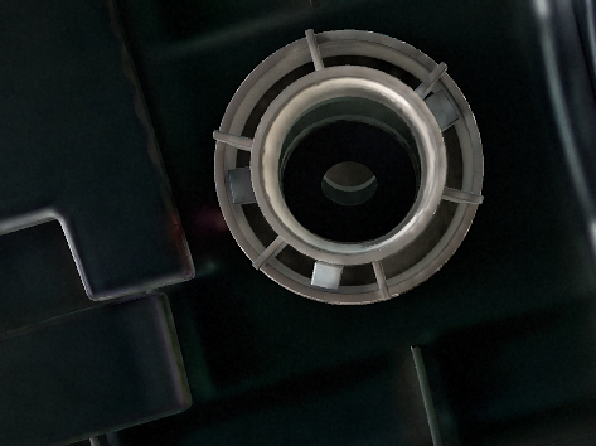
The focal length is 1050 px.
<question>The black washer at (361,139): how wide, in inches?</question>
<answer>Roughly 0.9 inches</answer>
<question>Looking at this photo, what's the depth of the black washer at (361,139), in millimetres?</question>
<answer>Roughly 184 millimetres</answer>
